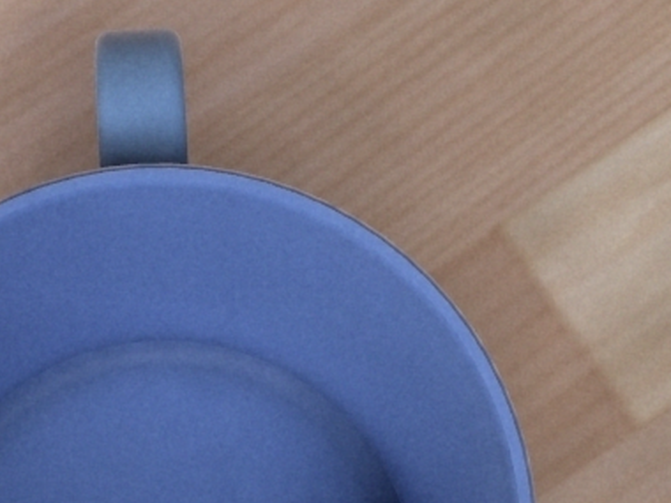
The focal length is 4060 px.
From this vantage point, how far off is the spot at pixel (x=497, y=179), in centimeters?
59.2 cm.
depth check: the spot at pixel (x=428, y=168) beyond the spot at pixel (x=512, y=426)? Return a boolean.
True
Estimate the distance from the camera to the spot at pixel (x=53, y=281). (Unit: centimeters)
52.8 cm.
